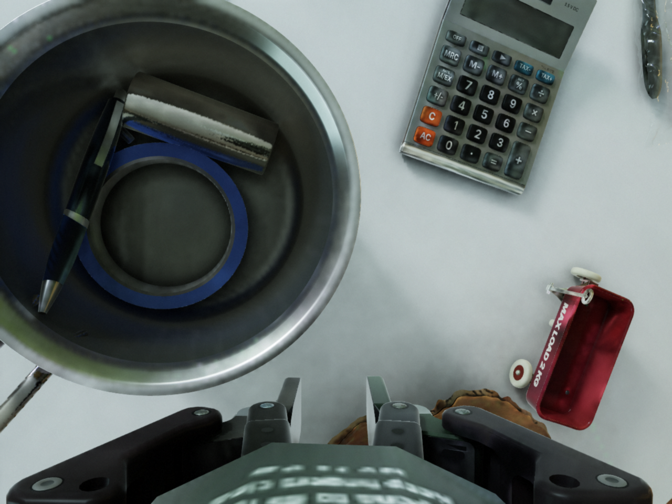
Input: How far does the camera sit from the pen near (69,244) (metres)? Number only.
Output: 0.228
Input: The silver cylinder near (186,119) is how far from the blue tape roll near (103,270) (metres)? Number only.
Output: 0.095
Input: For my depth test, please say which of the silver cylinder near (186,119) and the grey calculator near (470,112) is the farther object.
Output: grey calculator
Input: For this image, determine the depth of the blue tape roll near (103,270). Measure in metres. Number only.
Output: 0.272
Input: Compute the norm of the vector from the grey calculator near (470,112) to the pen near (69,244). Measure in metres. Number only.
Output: 0.260
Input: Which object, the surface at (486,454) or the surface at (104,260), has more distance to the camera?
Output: surface at (104,260)
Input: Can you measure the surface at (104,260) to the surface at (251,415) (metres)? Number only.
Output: 0.177
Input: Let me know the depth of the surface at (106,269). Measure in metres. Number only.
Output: 0.272
